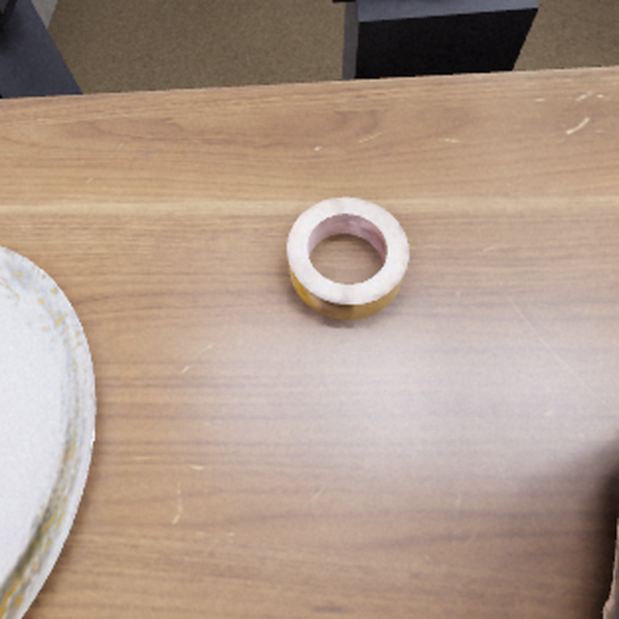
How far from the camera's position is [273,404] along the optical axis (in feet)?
1.035

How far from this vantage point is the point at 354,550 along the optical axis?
0.294 m

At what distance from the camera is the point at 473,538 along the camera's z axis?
29.7 centimetres

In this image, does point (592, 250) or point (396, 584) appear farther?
point (592, 250)

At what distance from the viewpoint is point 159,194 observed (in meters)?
0.361

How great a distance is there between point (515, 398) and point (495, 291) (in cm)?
6.0

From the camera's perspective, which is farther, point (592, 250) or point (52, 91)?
point (52, 91)

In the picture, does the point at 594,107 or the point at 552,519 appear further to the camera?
the point at 594,107

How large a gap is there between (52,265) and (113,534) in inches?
6.67

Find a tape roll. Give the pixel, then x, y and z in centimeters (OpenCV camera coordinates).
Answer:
(362,295), at (2.6, -1.2, 30.8)

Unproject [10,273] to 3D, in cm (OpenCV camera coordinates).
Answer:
(-20.1, -2.5, 32.9)

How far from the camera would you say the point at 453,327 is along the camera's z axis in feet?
1.084

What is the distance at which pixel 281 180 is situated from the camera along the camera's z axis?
36.4 cm

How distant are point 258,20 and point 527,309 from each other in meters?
1.582

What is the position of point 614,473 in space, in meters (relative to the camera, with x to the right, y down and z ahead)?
(0.142, 0.072, 0.307)

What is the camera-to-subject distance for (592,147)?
1.215 ft

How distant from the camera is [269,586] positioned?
0.947 feet

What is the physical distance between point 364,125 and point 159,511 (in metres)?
0.280
